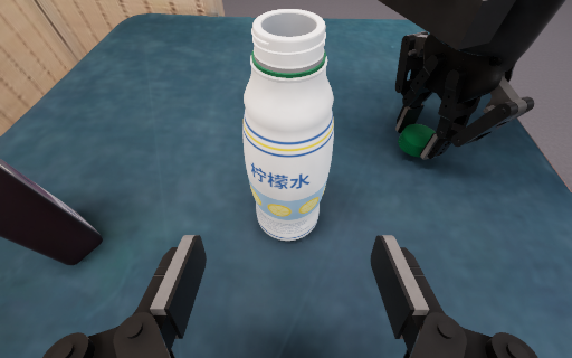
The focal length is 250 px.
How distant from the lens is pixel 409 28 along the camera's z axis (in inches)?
20.95

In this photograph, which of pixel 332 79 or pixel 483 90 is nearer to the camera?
pixel 483 90

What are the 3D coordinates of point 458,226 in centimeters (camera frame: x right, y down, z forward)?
(18.2, 5.0, 26.1)

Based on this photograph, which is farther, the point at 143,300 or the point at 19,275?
the point at 19,275

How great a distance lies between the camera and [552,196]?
0.283 metres

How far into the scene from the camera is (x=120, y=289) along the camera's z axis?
0.741ft

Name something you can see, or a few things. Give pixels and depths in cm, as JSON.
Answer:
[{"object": "white bottle", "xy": [284, 63], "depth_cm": 11.3}, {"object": "dark brown bottle", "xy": [29, 213], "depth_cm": 18.3}, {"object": "green cap", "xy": [413, 133], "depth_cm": 29.8}]

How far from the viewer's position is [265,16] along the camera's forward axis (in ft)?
0.393

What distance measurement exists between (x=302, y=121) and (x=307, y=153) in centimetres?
2.3

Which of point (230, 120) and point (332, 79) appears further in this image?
point (332, 79)

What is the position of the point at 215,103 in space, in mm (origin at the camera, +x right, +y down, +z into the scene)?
(-110, -117, 383)

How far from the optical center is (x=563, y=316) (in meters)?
0.212

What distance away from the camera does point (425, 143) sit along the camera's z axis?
0.288 meters

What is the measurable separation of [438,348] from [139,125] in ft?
1.311

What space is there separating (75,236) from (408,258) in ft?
0.880

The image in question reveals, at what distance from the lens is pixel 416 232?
10.15 inches

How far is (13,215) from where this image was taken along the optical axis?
0.577 feet

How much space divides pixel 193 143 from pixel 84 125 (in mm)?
168
